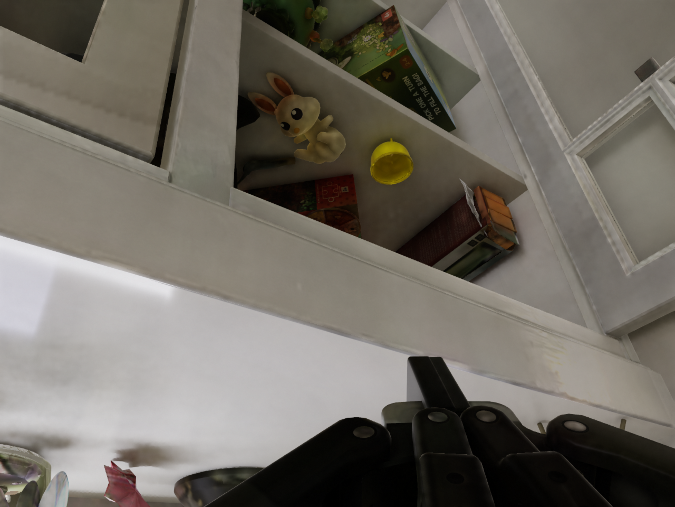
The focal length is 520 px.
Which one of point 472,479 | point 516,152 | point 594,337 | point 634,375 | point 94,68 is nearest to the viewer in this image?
point 472,479

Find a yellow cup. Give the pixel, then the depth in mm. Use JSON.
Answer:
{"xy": [385, 165], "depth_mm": 730}

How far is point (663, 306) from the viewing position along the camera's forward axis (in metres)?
0.553

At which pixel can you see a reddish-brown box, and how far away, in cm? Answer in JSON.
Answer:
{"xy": [465, 222], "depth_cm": 77.7}

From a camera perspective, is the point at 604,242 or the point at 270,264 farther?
the point at 604,242

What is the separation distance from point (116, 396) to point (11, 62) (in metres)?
0.223

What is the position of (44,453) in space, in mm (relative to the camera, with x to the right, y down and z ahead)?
(-249, 170, 441)

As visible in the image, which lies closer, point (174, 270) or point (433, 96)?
point (174, 270)

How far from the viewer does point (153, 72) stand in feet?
1.237

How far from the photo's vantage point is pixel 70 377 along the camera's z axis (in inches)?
13.08

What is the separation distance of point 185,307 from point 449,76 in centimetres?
82.7

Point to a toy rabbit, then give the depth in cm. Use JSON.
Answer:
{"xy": [322, 140], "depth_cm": 63.1}

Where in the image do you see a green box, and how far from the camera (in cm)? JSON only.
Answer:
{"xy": [373, 34], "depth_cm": 83.8}

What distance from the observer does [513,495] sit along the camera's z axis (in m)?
0.098

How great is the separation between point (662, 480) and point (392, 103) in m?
0.611

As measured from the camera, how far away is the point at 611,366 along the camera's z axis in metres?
0.517

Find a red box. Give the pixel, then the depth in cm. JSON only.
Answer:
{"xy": [291, 194], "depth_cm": 73.9}

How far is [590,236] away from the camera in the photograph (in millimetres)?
646

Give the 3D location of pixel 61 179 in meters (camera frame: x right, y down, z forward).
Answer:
(-0.133, -0.036, 0.251)

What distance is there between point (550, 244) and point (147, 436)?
58.0 centimetres

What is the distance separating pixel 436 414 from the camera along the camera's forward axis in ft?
0.407

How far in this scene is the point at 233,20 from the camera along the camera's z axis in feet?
1.581
